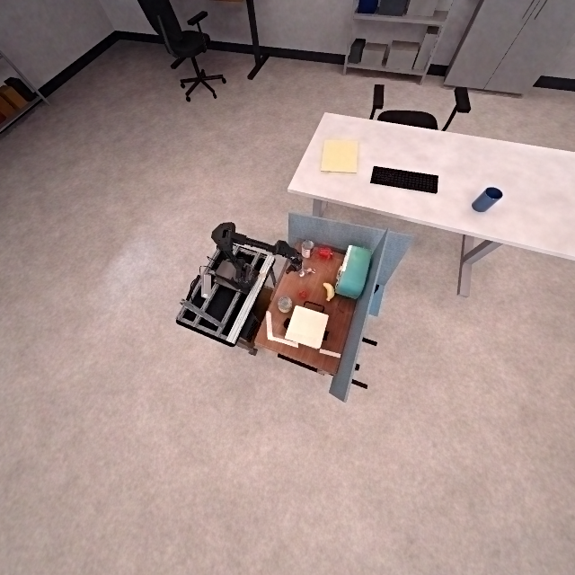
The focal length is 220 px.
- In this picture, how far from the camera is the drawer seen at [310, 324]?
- Looks like 0.91 m.
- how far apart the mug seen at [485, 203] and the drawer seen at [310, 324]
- 1.07 m
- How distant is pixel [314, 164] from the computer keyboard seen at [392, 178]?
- Roughly 0.47 m in a straight line.
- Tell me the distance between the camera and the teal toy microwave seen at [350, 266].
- The camera is 0.95 m from the teal toy microwave seen at [350, 266].
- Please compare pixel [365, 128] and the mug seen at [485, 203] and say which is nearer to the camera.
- The mug seen at [485, 203] sits closer.
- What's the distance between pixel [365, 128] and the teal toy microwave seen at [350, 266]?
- approx 1.11 m
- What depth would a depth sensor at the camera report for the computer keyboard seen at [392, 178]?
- I'd say 1.22 m.
